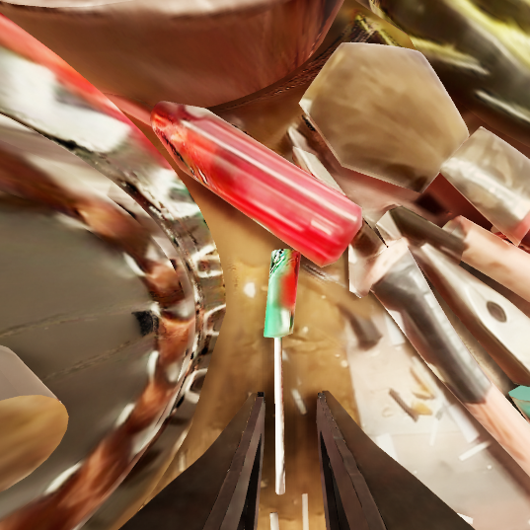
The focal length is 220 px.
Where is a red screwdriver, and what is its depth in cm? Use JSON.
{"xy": [309, 223], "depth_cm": 8.2}
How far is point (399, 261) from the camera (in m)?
0.091
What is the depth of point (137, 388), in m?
0.071
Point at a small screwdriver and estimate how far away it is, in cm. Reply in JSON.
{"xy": [275, 318], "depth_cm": 8.3}
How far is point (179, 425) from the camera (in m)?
0.086
